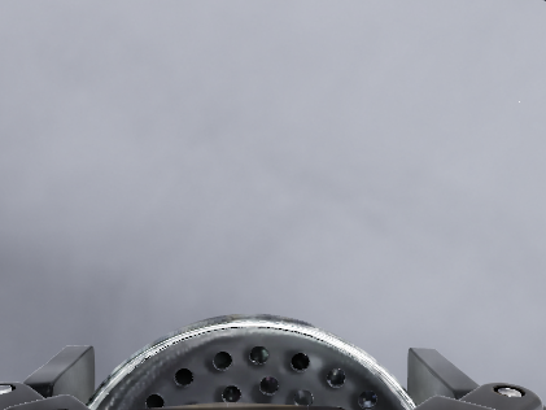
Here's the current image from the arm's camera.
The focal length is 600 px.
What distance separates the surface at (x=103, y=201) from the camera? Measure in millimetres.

235 mm or so.

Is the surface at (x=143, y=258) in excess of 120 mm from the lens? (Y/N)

Y

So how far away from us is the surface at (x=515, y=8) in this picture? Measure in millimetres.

I'd estimate 248 mm.

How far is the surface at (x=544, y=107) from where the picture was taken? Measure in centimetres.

About 24.9 cm from the camera.

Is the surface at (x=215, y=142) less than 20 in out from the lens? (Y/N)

Y

